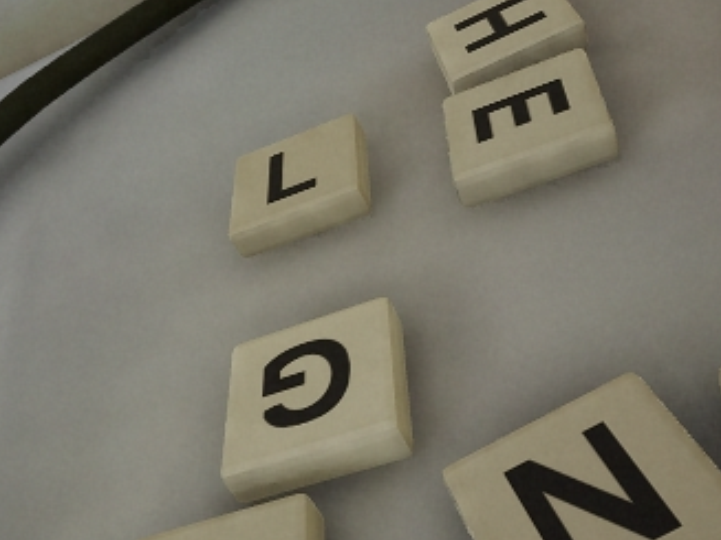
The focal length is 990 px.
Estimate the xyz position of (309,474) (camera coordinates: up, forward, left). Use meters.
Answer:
(-0.019, 0.092, 0.005)

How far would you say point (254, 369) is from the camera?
0.10m

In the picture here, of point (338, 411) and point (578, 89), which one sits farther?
point (578, 89)

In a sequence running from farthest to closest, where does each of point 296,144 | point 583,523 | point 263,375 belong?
point 296,144 > point 263,375 > point 583,523

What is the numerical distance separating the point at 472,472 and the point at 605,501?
0.036 ft

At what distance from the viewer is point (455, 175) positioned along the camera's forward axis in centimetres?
11.2

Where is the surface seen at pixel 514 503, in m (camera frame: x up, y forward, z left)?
(-0.018, 0.078, -0.012)

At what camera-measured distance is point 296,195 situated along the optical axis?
122 mm

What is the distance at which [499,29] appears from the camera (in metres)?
0.13

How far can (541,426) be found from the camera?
82mm

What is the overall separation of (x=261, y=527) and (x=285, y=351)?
0.068ft

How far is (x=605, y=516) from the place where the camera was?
74 millimetres

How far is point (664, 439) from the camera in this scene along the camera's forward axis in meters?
0.08

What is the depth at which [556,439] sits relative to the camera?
80mm

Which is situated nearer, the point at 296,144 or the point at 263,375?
the point at 263,375

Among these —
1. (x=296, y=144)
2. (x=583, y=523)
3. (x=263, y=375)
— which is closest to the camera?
(x=583, y=523)

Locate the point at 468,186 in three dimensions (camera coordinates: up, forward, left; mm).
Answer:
(9, 111, -12)

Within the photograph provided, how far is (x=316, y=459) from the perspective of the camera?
0.09 metres

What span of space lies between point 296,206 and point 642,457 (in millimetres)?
56

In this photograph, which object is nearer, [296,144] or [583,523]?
[583,523]

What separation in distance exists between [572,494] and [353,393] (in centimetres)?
2.4
